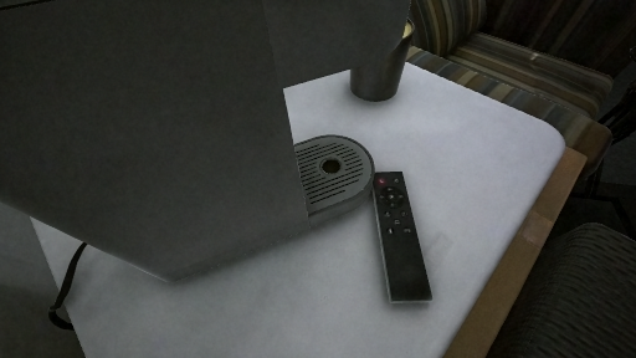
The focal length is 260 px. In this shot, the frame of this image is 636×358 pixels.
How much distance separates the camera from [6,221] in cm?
64.1

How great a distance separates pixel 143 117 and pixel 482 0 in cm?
118.6

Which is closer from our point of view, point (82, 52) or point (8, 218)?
point (82, 52)

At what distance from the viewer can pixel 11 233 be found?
628mm

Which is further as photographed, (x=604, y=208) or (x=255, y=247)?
(x=604, y=208)

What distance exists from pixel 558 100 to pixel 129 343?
1.091 metres

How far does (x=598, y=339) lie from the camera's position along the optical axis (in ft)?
0.927

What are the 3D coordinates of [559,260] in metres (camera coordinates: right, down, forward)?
(0.331, 0.111, 0.359)

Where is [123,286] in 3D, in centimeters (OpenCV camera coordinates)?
(-20.9, 11.6, 28.2)

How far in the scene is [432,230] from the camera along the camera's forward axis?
0.991 ft

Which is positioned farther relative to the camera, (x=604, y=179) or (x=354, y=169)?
(x=604, y=179)

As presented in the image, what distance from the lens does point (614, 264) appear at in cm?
32.9

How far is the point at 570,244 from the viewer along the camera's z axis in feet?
1.201

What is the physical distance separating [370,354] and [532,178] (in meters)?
0.294

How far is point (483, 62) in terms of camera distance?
0.871m

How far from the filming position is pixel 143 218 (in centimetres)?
18.5

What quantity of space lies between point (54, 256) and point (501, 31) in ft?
4.478
